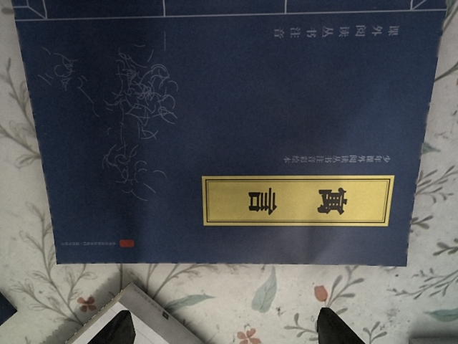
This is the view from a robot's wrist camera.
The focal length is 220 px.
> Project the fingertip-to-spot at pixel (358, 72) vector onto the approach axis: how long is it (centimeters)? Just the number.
4.0
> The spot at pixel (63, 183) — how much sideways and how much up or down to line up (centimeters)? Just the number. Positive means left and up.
[7.9, 4.7]
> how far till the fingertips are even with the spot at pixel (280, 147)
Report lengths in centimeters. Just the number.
3.5
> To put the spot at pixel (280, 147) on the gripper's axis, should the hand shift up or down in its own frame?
up
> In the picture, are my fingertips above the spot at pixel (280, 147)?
no
